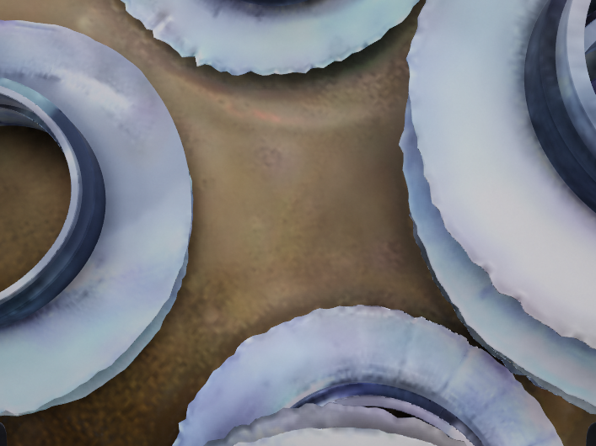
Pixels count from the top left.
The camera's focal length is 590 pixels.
The distance between the camera and the surface at (377,272) comes out to 17.3cm.
Along the camera's viewing axis, the surface at (127,312) is 15.2cm out.
The z-distance from the camera to the surface at (572,71) is 10.5cm.
The distance of the surface at (377,272) from the surface at (179,311) is about 5.8cm.
